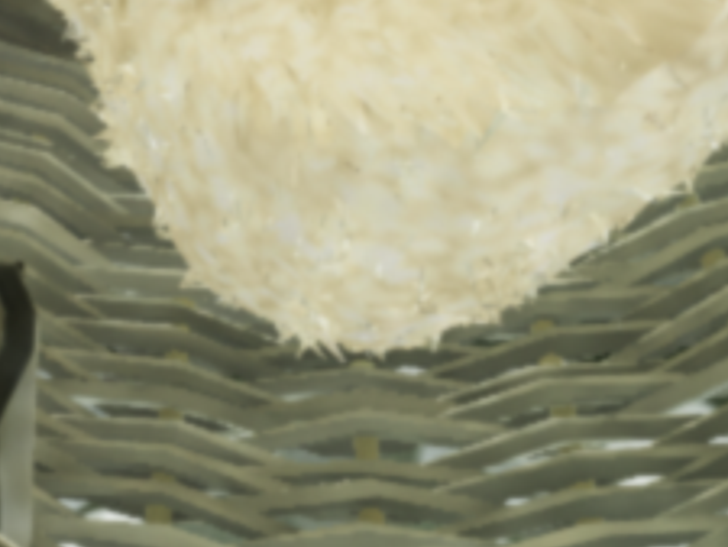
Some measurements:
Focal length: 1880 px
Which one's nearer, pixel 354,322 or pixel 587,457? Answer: pixel 354,322
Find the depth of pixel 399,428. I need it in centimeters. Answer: 23.7cm
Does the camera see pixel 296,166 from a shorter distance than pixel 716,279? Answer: yes
